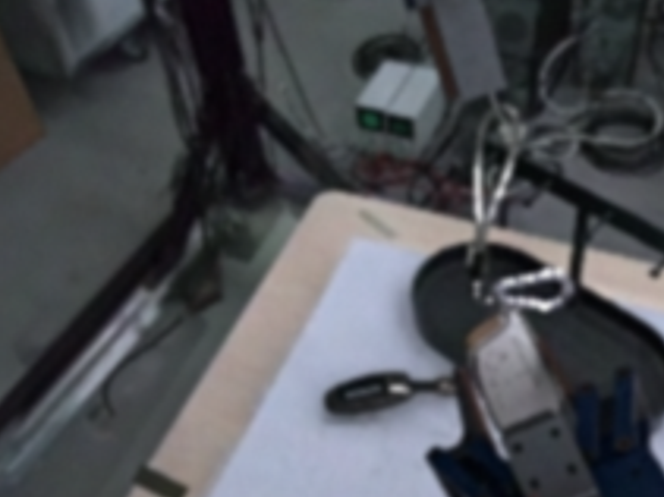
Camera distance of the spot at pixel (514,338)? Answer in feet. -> 1.4 feet
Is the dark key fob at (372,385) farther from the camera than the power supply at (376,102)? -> no
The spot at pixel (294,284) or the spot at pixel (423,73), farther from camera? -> the spot at pixel (423,73)
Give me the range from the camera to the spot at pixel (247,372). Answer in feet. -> 2.9 feet
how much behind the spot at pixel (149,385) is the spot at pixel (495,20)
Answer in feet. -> 0.9 feet
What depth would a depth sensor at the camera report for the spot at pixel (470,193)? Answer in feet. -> 6.3 feet
